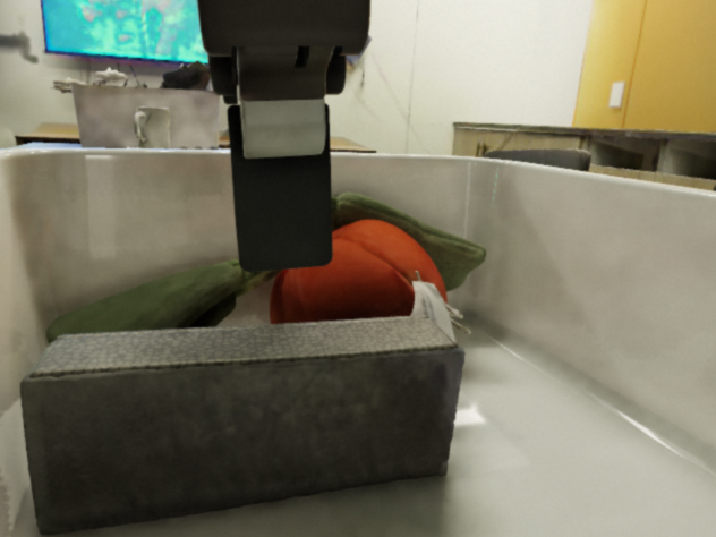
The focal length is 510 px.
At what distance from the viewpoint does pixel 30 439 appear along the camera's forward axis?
133mm

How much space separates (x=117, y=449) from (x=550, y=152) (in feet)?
4.833

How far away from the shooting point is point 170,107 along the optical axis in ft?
4.317

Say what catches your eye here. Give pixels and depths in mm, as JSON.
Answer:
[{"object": "dark grey block", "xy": [112, 449], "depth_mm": 140}, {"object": "mug", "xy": [159, 128], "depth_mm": 1246}]

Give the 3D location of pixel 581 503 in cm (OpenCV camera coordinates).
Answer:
(7.3, 7.7, 16.8)

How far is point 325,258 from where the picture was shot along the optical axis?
118 millimetres

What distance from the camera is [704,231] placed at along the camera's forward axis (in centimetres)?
19.6

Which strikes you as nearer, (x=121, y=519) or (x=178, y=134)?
(x=121, y=519)

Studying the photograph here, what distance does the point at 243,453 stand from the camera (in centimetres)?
15.1

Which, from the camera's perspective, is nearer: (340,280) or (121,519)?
(121,519)

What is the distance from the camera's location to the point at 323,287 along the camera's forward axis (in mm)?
200

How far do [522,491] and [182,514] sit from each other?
4.29 inches

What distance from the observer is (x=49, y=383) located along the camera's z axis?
13.0 cm

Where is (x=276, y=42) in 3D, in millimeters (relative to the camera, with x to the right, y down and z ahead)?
(-13, -36, 80)

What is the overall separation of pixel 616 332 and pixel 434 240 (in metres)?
0.091

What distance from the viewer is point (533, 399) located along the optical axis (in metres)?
0.230

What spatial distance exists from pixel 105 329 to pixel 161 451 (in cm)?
5.6

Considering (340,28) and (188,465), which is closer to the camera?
(340,28)
